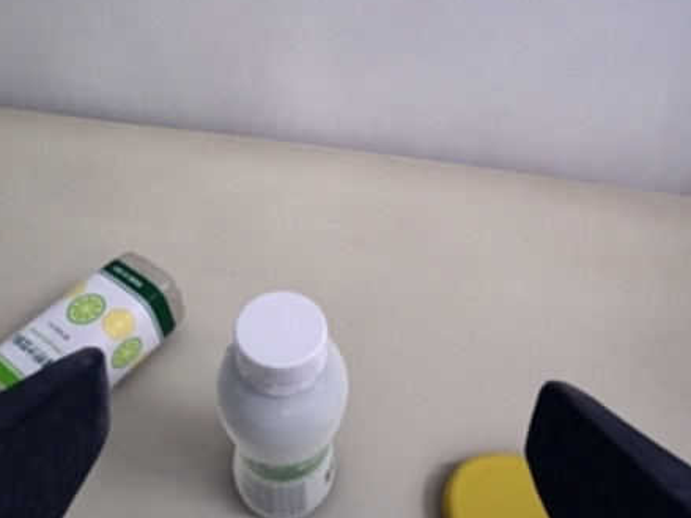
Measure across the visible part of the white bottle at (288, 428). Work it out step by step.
Actual size ≈ 5.2 cm
Opposite edges: (226, 431), (338, 427)
Size in the image = √((338 - 226)² + (431 - 427)²) = 112 px
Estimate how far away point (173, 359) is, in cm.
39.5
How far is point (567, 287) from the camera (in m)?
0.463
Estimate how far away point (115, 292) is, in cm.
36.0
